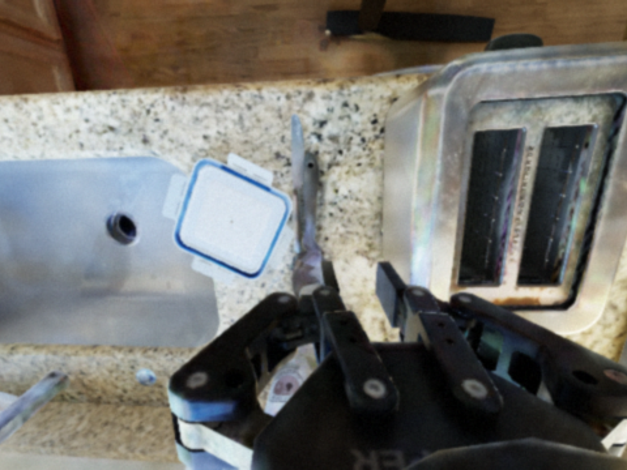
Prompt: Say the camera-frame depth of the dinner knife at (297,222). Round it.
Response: Roughly 46 cm

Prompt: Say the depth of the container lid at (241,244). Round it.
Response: Roughly 48 cm

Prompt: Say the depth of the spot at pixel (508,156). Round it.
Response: Roughly 26 cm

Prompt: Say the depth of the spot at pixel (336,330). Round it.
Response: Roughly 9 cm

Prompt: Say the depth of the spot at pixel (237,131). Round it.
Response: Roughly 43 cm

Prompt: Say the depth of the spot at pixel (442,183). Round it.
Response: Roughly 23 cm

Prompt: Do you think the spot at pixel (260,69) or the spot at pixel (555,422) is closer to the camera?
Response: The spot at pixel (555,422)

